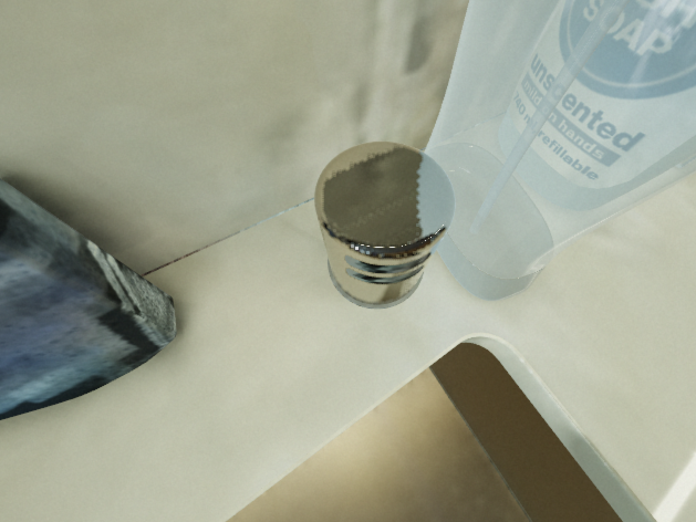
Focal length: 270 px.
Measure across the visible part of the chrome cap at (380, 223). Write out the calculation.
Real size ~ 3.9 cm
Edge pixels: (315, 188), (434, 252)
Size in pixels = sqrt((434 - 315)**2 + (252 - 188)**2) = 135 px
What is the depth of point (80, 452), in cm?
8.9
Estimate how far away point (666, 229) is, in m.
0.146
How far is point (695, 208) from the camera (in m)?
0.155
